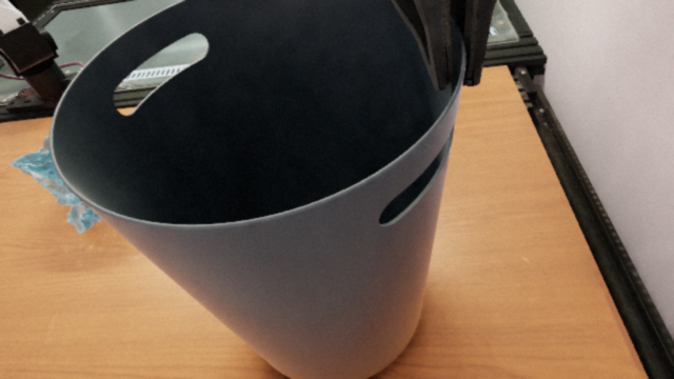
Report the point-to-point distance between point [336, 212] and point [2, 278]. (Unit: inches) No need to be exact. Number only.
23

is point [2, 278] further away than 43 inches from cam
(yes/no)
No

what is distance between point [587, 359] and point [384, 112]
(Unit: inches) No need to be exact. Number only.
11

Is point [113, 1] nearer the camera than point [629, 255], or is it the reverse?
point [629, 255]

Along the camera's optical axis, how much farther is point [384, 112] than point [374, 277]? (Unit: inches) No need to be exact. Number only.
5

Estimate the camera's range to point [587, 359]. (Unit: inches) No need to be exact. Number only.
15

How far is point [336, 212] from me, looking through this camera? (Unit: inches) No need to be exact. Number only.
6

